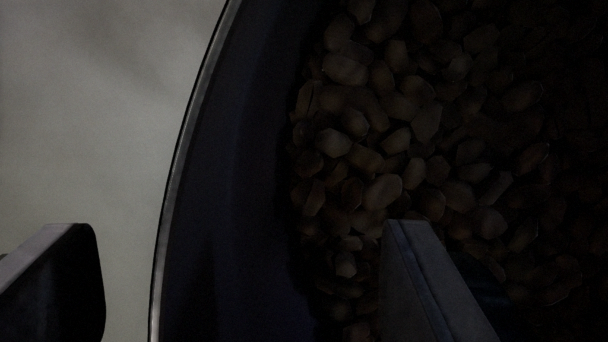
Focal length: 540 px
the beans located at (411,127) lateral side vs the fingertips - Right
hand-cam up/down offset from the tool axis to the beans located at (411,127) - Up 0.008 m
wrist cam up-down from the tool axis to the surface at (72,97) - Up 0.015 m
L/R offset from the fingertips to the surface at (605,33) - Right 0.095 m
hand-cam up/down offset from the tool axis to the surface at (605,33) - Up 0.034 m
fingertips to the beans located at (411,127) along approach axis - 0.070 m
fingertip-to-surface at (115,154) distance - 0.093 m
sideways alignment to the surface at (72,97) - Left 0.060 m
